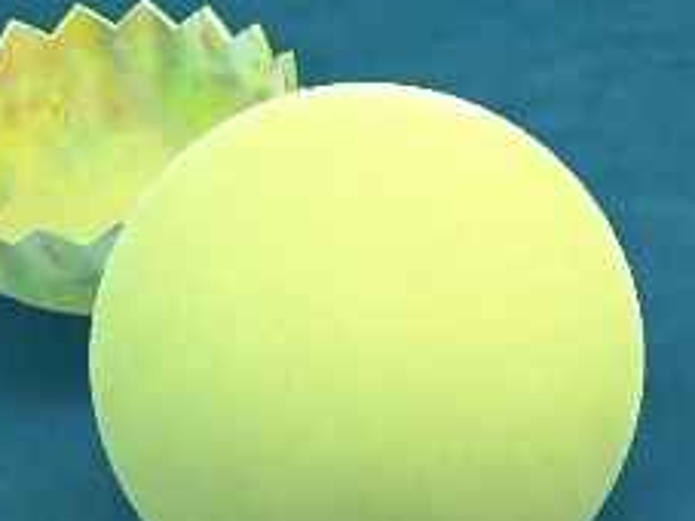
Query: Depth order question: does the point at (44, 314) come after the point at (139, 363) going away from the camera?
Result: yes
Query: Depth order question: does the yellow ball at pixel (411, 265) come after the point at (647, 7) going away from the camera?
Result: no
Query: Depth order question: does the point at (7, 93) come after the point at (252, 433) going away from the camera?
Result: yes
